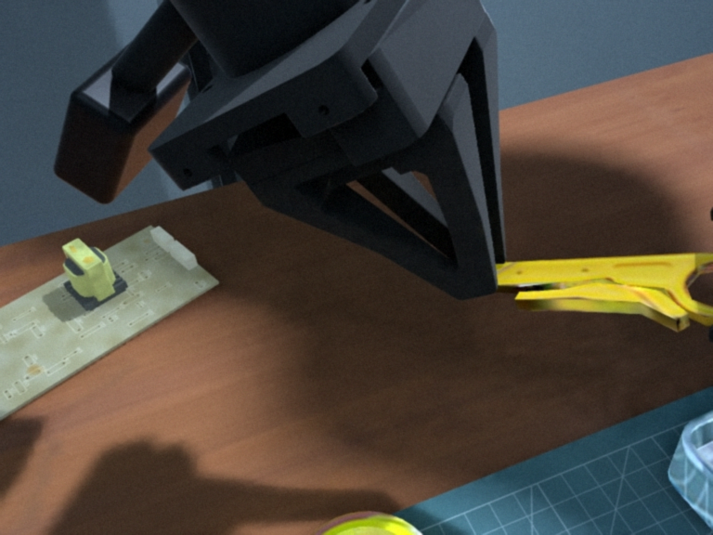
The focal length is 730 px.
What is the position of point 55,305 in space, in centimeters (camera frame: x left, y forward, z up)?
(14.9, 36.2, -1.9)

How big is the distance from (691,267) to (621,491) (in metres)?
0.10

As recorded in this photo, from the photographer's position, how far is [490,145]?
0.21 m

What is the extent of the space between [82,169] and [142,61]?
4.5 centimetres

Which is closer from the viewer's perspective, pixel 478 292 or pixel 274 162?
pixel 274 162

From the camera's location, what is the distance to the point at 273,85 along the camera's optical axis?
156 millimetres

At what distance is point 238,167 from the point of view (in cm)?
20.6

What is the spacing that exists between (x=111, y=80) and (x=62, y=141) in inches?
1.04

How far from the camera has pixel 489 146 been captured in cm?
21.5

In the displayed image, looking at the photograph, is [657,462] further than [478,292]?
Yes

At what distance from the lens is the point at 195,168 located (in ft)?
0.59

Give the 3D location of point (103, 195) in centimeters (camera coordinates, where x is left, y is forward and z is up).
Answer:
(8.5, 24.6, 2.4)

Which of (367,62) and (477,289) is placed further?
(477,289)

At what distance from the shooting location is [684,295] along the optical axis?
20.4 cm

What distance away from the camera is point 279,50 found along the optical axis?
0.18 m

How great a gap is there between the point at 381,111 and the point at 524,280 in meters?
0.10

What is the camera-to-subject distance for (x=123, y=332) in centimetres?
34.4
